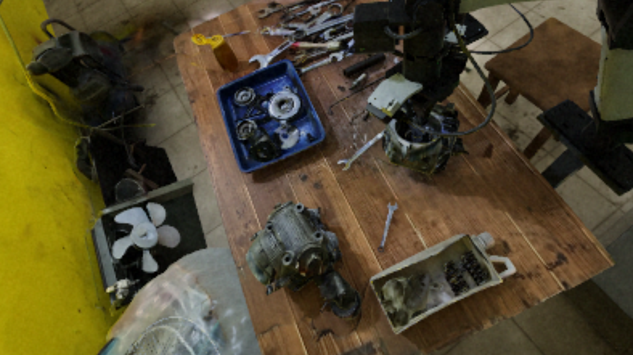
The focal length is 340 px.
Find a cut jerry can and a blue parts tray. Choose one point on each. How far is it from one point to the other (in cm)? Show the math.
Cut jerry can: pixel (424, 262), depth ≈ 65.7 cm
Blue parts tray: pixel (273, 76), depth ≈ 93.2 cm
Offset across the image ≈ 51.9 cm
Depth offset = 93.2 - 65.7 = 27.5 cm
Total distance = √(offset across the image² + depth offset²) = √(51.9² + 27.5²) = 58.7 cm
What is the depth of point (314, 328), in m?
0.64
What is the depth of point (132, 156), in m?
1.55
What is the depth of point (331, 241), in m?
0.64
